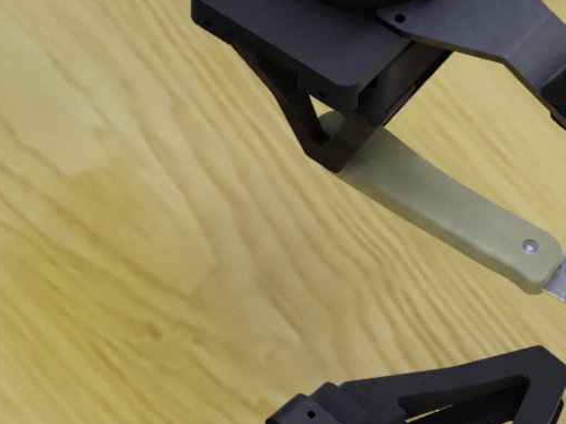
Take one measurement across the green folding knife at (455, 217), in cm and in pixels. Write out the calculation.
Physical size ≈ 2.1 cm
Endpoints: (441, 240), (473, 190)
Apparent size = √((473 - 441)² + (240 - 190)²) = 59 px
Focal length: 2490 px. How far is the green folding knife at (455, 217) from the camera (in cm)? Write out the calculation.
Distance = focal length × physical size / apparent size = 2490 × 2.1 / 59 = 88.6 cm
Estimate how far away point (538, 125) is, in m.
1.027
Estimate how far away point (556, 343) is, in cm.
96.1
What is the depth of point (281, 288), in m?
0.978
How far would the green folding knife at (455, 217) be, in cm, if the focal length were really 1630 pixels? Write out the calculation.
Distance = focal length × physical size / apparent size = 1630 × 2.1 / 59 = 58.0 cm
